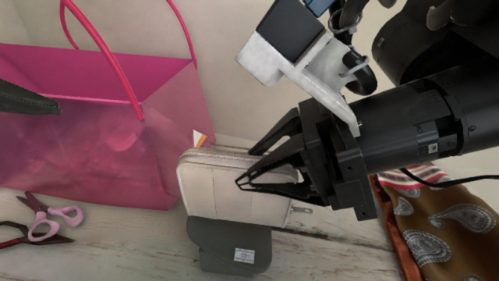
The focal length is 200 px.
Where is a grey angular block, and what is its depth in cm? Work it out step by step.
Pixel: (214, 241)
Opposite edges: (194, 243), (272, 253)
Size in the image = √((272 - 194)² + (253 - 243)²) = 79 px
Actual size ≈ 9.0 cm
Distance from the camera = focal length × actual size / size in the image = 200 × 9.0 / 79 = 22.8 cm
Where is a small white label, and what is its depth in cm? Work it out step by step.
Pixel: (241, 255)
Opposite edges: (234, 254), (254, 257)
Size in the image = √((254 - 234)² + (257 - 254)²) = 20 px
Actual size ≈ 2.1 cm
Distance from the camera = focal length × actual size / size in the image = 200 × 2.1 / 20 = 21.0 cm
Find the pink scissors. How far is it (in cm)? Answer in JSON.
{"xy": [70, 222], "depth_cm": 29.9}
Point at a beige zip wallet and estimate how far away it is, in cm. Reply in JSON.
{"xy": [216, 172], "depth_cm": 17.9}
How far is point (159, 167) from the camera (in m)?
0.29
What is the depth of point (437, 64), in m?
0.15
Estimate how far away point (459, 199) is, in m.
0.32
